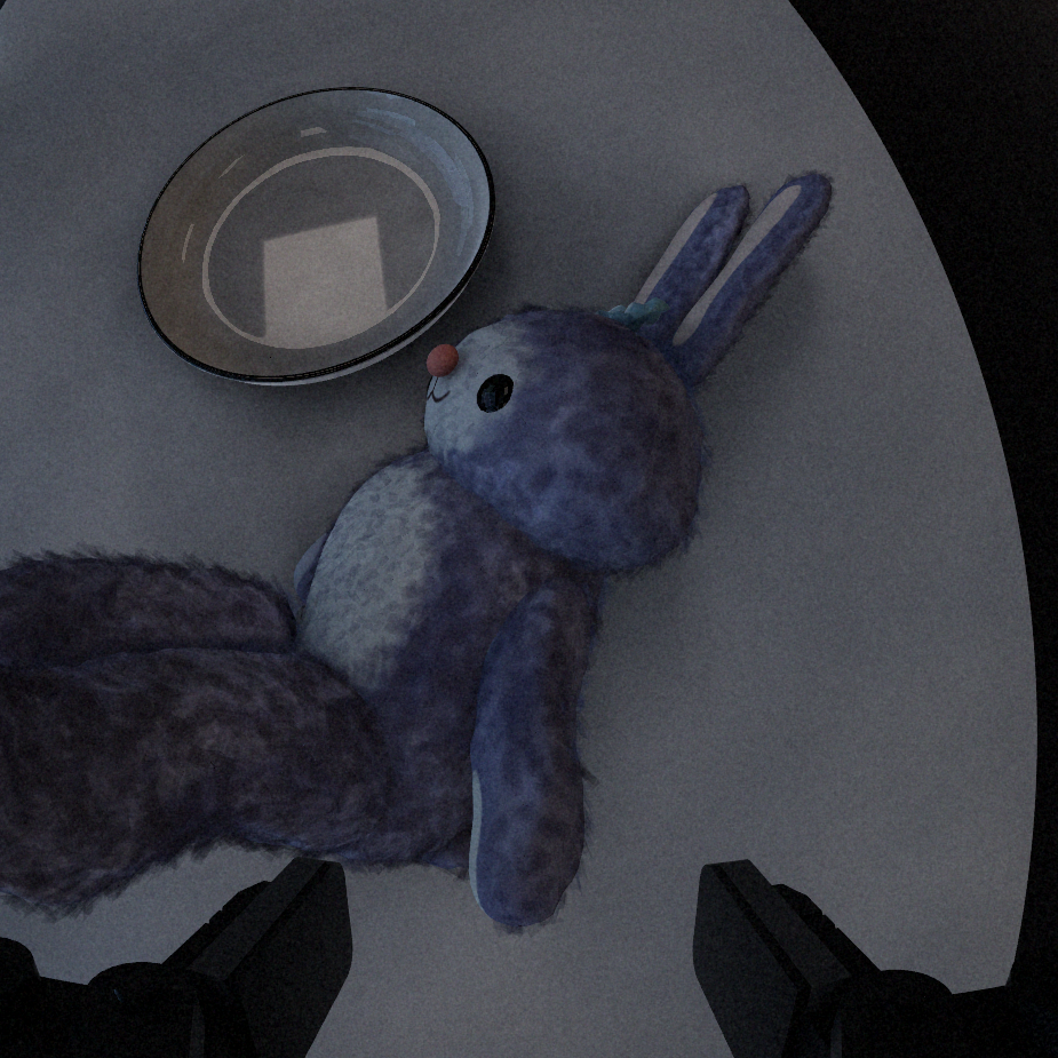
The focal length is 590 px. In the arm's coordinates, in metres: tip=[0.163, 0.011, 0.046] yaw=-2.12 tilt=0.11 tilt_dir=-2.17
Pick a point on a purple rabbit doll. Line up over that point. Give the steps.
Purple rabbit doll: at (232, 690)
Spot straight below the gripper: (502, 822)
Gap right in the picture ~ -0.065 m
Gap up in the picture ~ 0.027 m
Picture right, in the arm's axes = (cos(yaw), sin(yaw)) = (cos(-2.12), sin(-2.12)) = (-0.522, -0.853)
Picture up, in the arm's axes = (-sin(yaw), cos(yaw)) = (0.853, -0.522)
Move = gap right * picture right + gap up * picture up = -0.065 * (-0.522, -0.853) + 0.027 * (0.853, -0.522) = (0.057, 0.041) m
Target = tip + move = (0.163, 0.011) + (0.057, 0.041) = (0.220, 0.052) m
Distance to move = sqrt(0.057**2 + 0.041**2) = 0.070 m
Lined up to begin with (within 0.02 m)? 0.070 >= 0.02, so no
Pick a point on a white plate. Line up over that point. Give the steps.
White plate: at (286, 284)
Spot straight below the gripper: (502, 822)
Gap right in the picture ~ -0.102 m
Gap up in the picture ~ 0.203 m
Picture right, in the arm's axes = (cos(yaw), sin(yaw)) = (cos(-2.12), sin(-2.12)) = (-0.522, -0.853)
Picture up, in the arm's axes = (-sin(yaw), cos(yaw)) = (0.853, -0.522)
Move = gap right * picture right + gap up * picture up = -0.102 * (-0.522, -0.853) + 0.203 * (0.853, -0.522) = (0.226, -0.019) m
Target = tip + move = (0.163, 0.011) + (0.226, -0.019) = (0.389, -0.008) m
Distance to move = sqrt(0.226**2 + (-0.019)**2) = 0.227 m
Lined up to begin with (within 0.02 m)? 0.227 >= 0.02, so no
